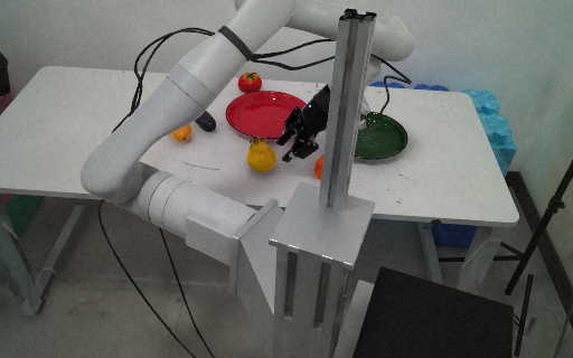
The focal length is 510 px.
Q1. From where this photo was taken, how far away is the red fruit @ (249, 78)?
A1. 1.58 meters.

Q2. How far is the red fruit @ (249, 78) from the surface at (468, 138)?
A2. 0.68 meters.

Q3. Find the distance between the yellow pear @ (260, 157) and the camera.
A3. 1.29 meters.

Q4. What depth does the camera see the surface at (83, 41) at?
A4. 1.90 meters.

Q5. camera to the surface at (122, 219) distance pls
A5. 1.98 meters.

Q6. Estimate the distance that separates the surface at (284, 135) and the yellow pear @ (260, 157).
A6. 0.08 meters.

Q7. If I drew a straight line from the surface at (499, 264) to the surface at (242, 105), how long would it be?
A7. 1.11 meters.

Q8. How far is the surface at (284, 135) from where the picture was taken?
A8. 1.30 meters.

